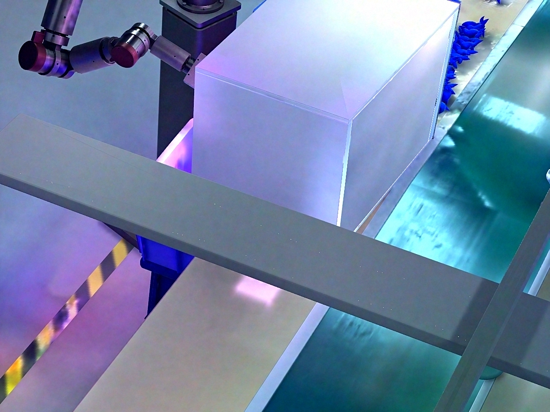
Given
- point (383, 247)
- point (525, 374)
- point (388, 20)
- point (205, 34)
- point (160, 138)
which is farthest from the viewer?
point (160, 138)

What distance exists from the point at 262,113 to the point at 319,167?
0.171m

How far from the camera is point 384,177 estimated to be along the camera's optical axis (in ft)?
11.611

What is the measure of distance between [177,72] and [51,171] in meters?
1.893

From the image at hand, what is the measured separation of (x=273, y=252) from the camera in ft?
7.629

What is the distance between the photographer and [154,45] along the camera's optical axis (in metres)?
3.660

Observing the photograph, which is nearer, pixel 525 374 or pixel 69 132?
pixel 525 374

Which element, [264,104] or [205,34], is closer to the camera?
[264,104]

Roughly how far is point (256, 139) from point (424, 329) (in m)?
1.158

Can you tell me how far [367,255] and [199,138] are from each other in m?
1.106

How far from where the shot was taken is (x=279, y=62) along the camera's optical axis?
330.1 cm

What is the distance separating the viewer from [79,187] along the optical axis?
2409 mm

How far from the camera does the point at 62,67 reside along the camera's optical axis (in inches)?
148.21

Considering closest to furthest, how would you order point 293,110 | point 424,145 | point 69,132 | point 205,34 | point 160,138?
point 69,132
point 293,110
point 424,145
point 205,34
point 160,138

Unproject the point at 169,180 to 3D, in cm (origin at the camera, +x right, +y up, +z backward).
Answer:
(-17.1, 4.1, -244.1)

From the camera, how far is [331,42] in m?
3.378

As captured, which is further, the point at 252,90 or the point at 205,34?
the point at 205,34

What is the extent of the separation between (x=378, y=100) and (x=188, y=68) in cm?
58.9

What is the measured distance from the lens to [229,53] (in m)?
3.312

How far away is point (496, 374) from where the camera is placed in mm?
3159

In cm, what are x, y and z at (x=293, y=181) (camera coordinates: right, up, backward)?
(4.1, 5.5, -332.4)

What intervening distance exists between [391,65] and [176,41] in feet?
3.509

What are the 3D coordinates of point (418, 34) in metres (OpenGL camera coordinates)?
(0.328, 0.394, -3.432)
